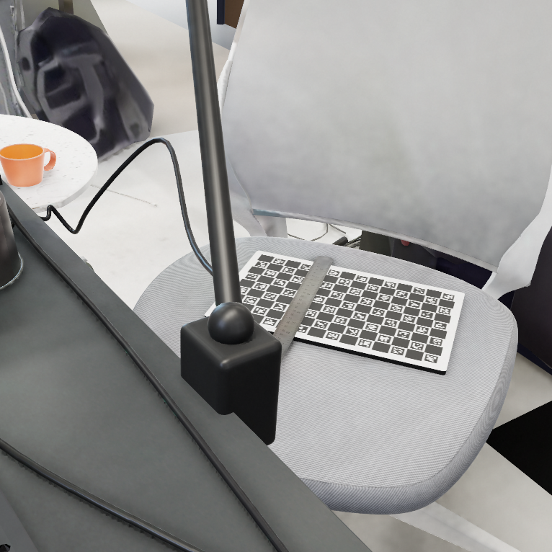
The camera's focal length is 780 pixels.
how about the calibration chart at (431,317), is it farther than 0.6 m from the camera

yes

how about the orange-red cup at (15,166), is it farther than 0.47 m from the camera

yes

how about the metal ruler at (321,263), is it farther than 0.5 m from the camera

yes

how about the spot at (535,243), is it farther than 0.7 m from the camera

yes

